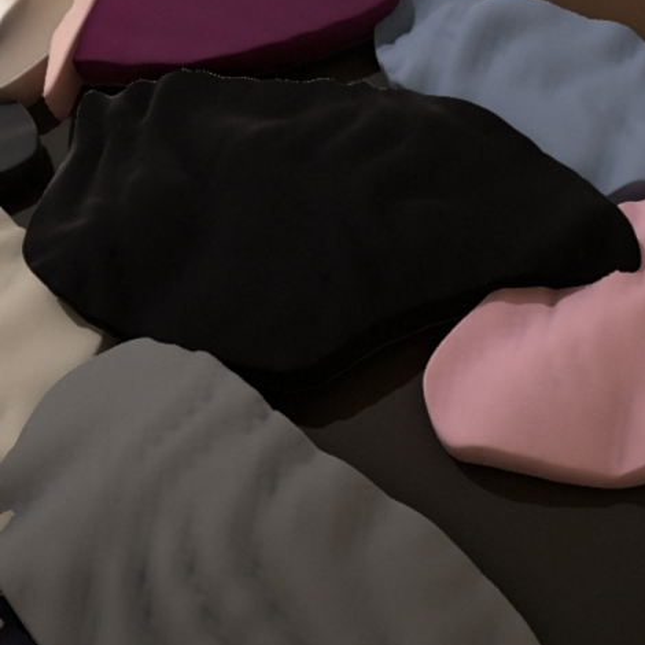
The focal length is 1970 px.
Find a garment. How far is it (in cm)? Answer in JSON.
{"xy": [360, 243], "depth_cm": 112.3}
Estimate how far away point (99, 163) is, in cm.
119.3
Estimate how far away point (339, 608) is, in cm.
102.2
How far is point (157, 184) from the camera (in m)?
1.148
